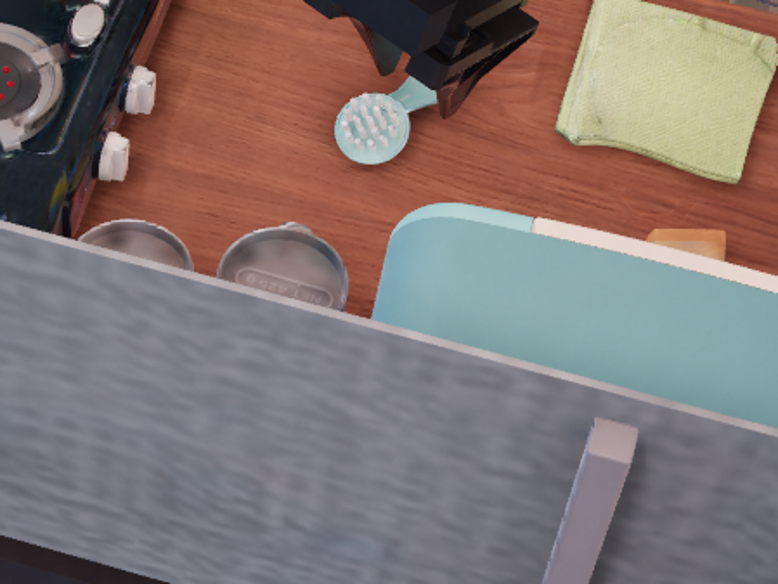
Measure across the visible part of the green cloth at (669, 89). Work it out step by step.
True size ≈ 10.6 cm
Edges: (575, 62), (758, 115)
Size in pixels = √((758 - 575)² + (115 - 62)²) = 191 px
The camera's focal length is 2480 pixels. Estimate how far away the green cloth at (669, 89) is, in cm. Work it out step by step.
Depth = focal length × true size / size in pixels = 2480 × 10.6 / 191 = 137.6 cm
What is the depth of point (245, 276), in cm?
123.4
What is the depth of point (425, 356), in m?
1.076
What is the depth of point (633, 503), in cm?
112.6
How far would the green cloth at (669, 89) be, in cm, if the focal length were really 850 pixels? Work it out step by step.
Depth = focal length × true size / size in pixels = 850 × 10.6 / 191 = 47.2 cm
